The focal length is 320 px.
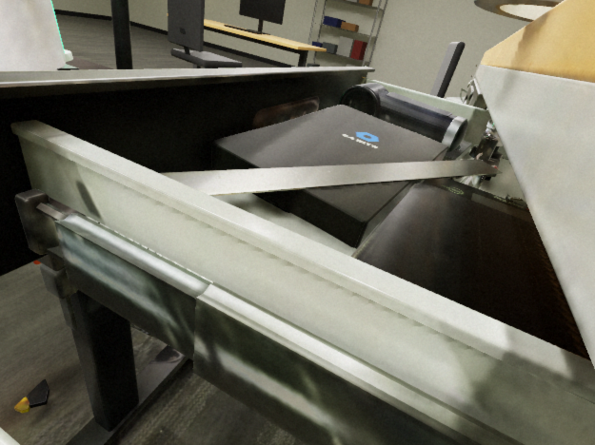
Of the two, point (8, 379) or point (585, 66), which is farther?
point (8, 379)

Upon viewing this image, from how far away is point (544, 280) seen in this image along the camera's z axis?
0.17 m

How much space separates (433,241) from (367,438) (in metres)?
0.12

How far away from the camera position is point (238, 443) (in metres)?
0.82

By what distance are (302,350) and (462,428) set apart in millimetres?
41

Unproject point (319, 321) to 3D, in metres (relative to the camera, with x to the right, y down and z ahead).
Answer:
(0.007, 0.031, 0.099)

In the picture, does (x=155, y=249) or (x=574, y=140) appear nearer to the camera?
(x=574, y=140)

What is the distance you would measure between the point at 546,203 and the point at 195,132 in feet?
0.66

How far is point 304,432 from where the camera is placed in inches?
3.80

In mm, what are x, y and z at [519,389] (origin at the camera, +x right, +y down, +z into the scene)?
(55, 41, 79)

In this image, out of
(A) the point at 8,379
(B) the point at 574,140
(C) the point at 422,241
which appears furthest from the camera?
(A) the point at 8,379

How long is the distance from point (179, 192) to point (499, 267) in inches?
6.38

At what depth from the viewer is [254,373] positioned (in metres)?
0.10

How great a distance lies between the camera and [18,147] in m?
0.13

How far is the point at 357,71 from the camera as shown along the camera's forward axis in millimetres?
467

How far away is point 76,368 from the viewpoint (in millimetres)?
900

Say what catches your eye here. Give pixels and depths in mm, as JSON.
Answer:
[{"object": "black case", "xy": [291, 138], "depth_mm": 266}, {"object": "flat strip", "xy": [282, 181], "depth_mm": 204}]

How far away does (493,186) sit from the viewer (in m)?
0.36
